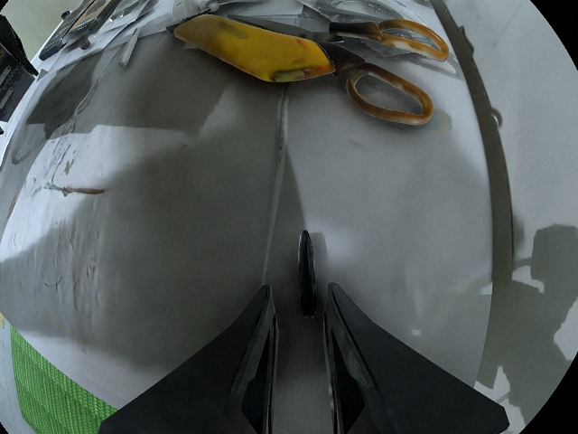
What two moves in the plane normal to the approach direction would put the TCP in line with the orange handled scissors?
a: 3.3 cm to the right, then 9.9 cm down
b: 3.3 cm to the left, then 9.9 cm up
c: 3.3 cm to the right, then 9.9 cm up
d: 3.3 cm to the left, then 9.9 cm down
c
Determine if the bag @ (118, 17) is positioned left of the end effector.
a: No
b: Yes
b
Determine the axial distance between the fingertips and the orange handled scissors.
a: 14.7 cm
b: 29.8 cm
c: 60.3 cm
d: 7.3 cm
d
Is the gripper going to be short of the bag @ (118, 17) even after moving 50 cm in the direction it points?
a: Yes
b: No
b
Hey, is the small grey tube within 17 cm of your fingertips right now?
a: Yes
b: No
b
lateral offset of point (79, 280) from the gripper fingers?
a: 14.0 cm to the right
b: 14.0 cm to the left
b
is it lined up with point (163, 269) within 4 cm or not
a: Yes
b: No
b
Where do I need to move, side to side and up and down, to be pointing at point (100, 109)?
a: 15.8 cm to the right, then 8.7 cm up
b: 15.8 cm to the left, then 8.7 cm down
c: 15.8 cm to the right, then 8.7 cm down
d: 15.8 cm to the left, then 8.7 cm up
d
